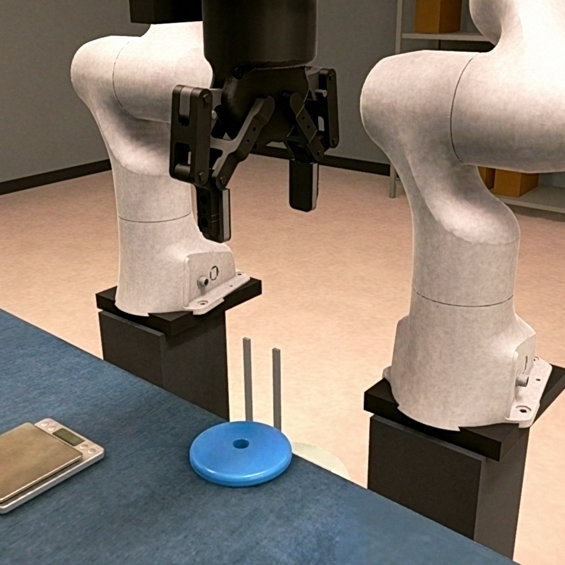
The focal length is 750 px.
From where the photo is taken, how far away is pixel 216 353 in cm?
119.4

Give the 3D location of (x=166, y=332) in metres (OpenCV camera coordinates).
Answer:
(-0.169, 0.073, 1.087)

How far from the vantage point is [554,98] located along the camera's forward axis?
660mm

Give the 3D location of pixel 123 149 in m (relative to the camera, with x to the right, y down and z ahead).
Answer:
(-0.222, -0.186, 1.048)

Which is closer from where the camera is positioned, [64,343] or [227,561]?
[227,561]

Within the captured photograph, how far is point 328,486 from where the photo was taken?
0.750m

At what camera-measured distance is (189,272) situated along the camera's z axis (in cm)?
110.6

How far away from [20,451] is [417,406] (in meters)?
0.428

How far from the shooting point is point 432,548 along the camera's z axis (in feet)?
2.187

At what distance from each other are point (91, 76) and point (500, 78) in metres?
0.587

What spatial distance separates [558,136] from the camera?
0.664m

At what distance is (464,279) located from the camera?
765 millimetres

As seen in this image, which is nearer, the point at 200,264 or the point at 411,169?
the point at 411,169

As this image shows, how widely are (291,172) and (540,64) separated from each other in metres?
0.277

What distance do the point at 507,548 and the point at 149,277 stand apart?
0.608 m

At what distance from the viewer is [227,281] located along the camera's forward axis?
3.943ft

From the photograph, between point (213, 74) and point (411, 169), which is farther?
point (411, 169)
